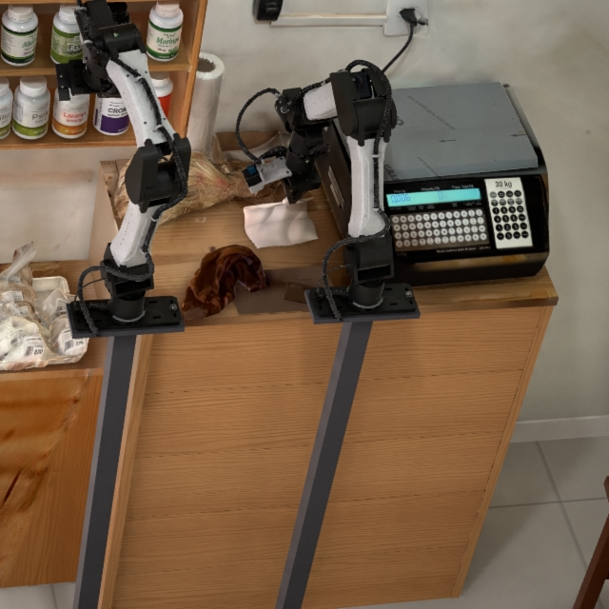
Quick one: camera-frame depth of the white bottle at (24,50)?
approx. 4.24 m

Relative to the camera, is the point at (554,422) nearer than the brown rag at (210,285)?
no

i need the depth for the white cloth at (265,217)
approx. 4.63 m

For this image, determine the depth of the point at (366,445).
approx. 4.82 m

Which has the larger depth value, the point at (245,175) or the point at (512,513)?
the point at (512,513)

